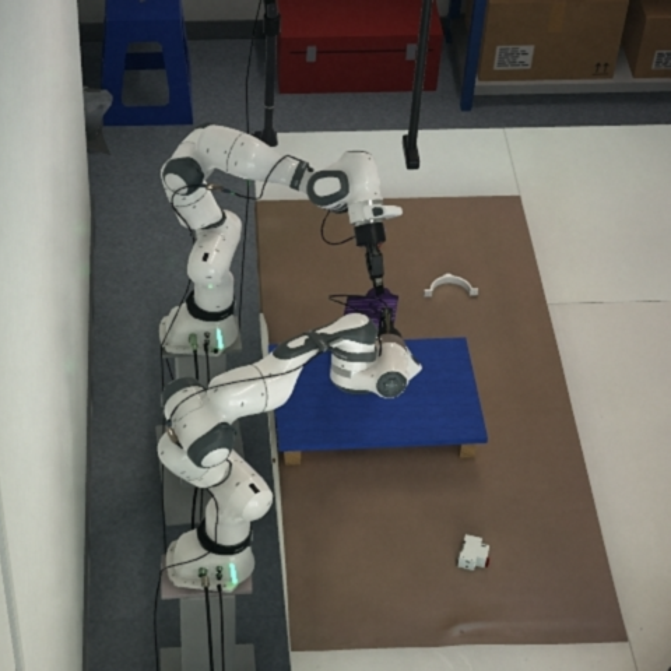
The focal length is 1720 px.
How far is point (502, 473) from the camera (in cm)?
444.1
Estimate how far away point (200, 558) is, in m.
4.233
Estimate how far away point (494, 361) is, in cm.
471.7
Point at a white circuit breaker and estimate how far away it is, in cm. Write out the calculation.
Pixel: (474, 550)
Edge pixels: (470, 570), (479, 536)
Span in pixels = √((479 - 470)² + (570 - 536)²) = 35 px
True span ≈ 8.6 cm
Depth = focal length · true span / span in pixels = 1720 · 8.6 / 35 = 422.6 cm
